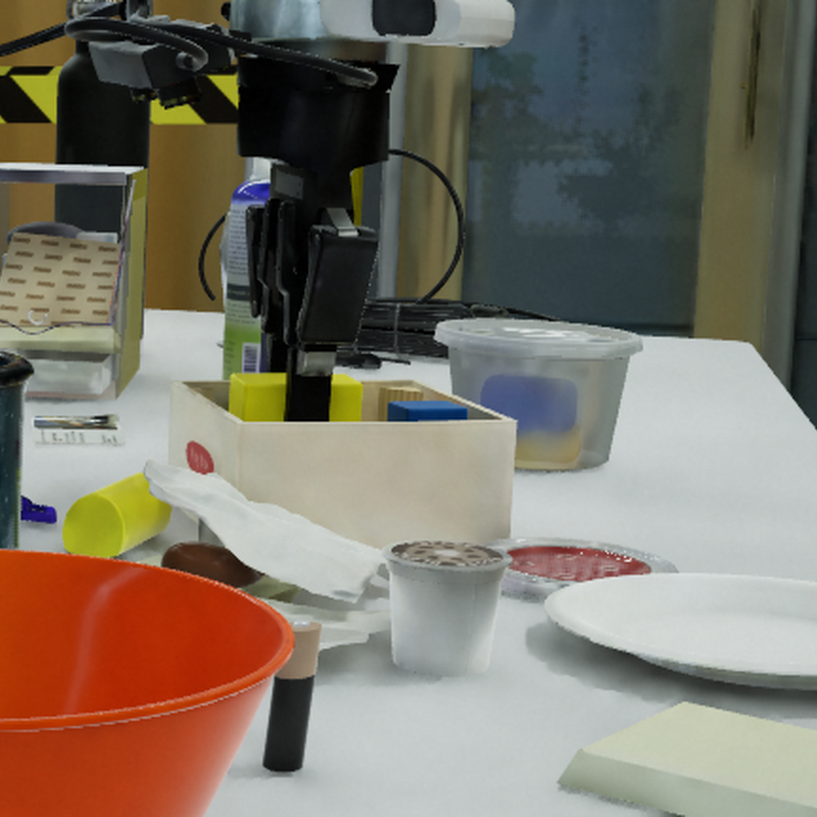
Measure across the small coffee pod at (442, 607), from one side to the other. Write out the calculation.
Actual size ≈ 3.8 cm
Edges: (391, 605), (497, 611)
Size in the image = √((497 - 391)² + (611 - 605)²) = 106 px
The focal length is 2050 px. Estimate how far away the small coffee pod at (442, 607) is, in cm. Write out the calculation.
Distance = focal length × actual size / size in the image = 2050 × 3.8 / 106 = 73.5 cm
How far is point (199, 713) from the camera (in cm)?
48.3
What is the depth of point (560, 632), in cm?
80.7
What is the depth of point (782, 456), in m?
1.227
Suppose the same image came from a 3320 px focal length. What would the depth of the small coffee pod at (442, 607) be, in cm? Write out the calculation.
Distance = focal length × actual size / size in the image = 3320 × 3.8 / 106 = 119.0 cm
